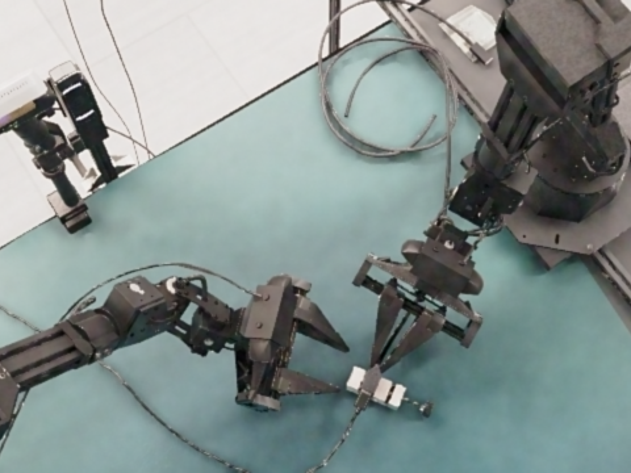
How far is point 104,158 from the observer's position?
1.18m

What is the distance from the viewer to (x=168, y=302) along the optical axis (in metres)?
0.97

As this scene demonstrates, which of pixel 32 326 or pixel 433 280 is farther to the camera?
pixel 32 326

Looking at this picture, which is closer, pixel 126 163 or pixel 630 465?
pixel 630 465

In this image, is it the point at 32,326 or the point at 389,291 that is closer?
the point at 389,291

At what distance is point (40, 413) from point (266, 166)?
0.42 m

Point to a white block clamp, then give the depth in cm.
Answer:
(393, 394), 109.5 cm

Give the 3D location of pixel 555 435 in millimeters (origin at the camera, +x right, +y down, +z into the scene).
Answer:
(280, 233, 1097)

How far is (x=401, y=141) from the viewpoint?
4.068ft

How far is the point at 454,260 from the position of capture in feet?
3.17

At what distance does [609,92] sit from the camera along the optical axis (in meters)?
0.94

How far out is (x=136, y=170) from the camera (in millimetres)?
1219

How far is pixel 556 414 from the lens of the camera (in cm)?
110.6

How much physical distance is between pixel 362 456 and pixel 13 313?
463mm

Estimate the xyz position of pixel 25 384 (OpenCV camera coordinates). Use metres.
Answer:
(-0.257, 0.131, 0.827)

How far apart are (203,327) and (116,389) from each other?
20.0 centimetres

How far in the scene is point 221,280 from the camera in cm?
117.0

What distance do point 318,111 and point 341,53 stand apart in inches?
3.45
